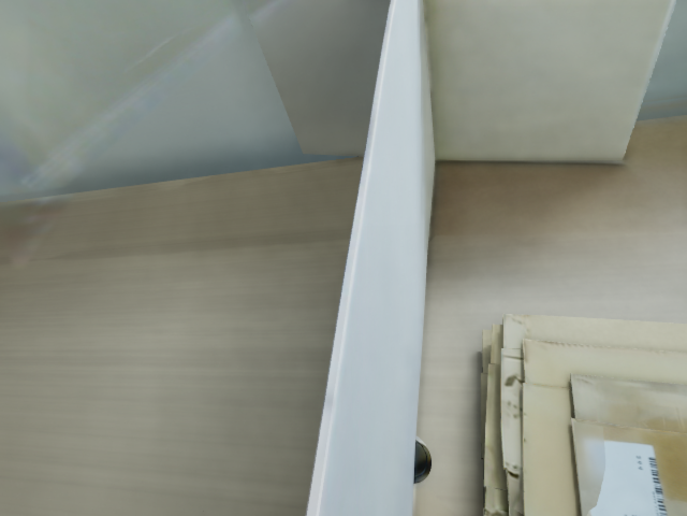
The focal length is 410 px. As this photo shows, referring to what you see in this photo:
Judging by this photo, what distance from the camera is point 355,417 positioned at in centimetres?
20.4

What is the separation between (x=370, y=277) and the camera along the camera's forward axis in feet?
0.815

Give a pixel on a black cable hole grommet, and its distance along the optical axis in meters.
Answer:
(420, 461), 0.516 meters

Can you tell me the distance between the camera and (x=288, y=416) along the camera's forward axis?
59.2 centimetres

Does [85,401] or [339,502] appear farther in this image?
[85,401]

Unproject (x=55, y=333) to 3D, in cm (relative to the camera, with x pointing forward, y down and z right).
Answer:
(80.5, 14.7, -56.1)

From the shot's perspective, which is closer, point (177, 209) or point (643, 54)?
point (643, 54)

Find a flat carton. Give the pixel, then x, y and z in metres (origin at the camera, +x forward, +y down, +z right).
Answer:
(527, 326), at (0.499, 0.082, 0.222)

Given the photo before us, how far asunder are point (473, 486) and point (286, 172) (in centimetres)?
69.3

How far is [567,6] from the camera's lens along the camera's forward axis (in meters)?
0.551

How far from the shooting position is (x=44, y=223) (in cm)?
104.4

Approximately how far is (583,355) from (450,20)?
0.491 meters

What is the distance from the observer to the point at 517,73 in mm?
641

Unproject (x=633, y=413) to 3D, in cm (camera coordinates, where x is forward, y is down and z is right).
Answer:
(40.8, 15.3, 28.7)

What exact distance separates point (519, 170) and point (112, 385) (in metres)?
0.808

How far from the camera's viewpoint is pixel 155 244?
888 mm

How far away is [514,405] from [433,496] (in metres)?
0.151

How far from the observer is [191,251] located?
33.36 inches
